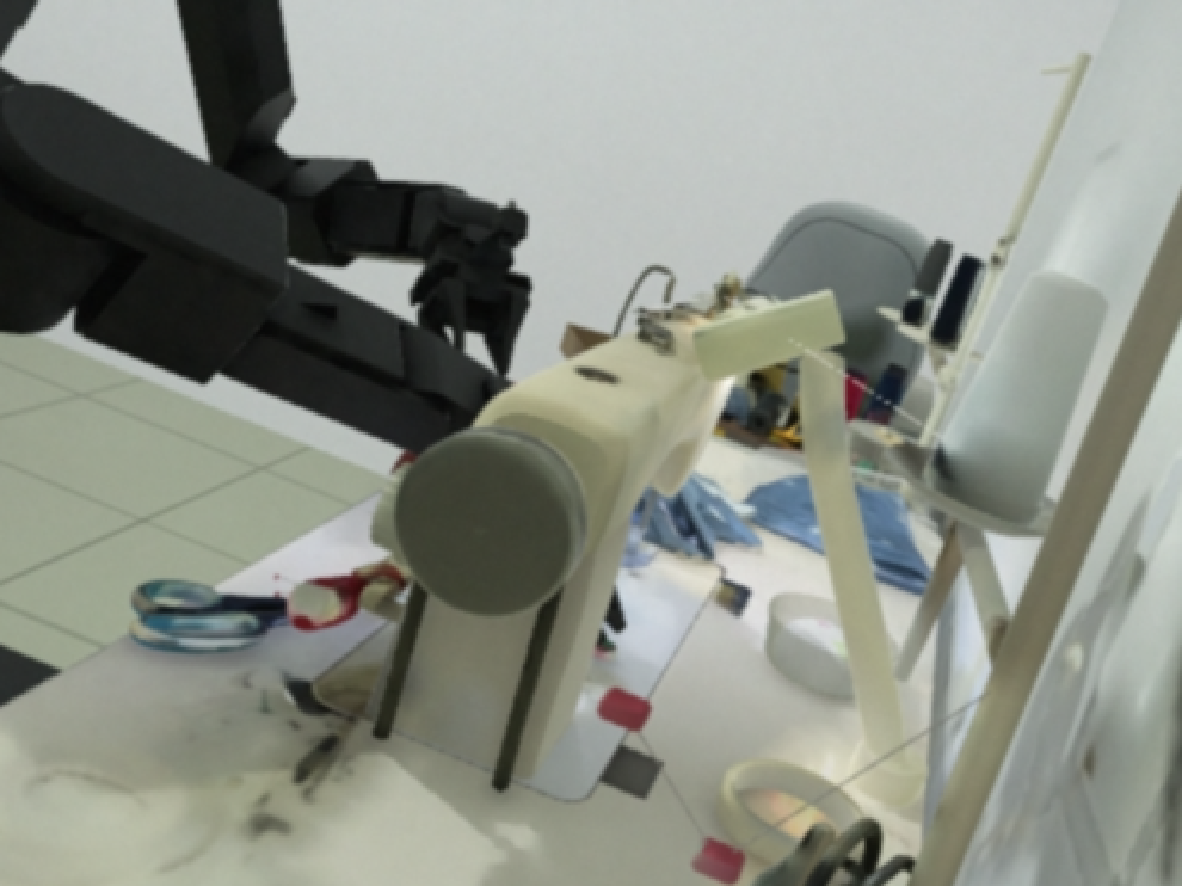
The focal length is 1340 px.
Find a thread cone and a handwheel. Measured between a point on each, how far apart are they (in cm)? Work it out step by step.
Thread cone: at (932, 278), depth ≈ 178.1 cm
Handwheel: at (493, 507), depth ≈ 66.9 cm
Gap across the image ≈ 49.0 cm
Depth gap = 178.1 − 66.9 = 111.2 cm
Distance = √(gap across the image² + depth gap²) = √(49.0² + 111.2²) = 121.5 cm
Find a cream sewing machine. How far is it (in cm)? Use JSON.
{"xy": [665, 397], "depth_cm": 83.2}
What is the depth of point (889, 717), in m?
0.91
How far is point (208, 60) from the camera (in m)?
1.32
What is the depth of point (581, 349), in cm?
170.1
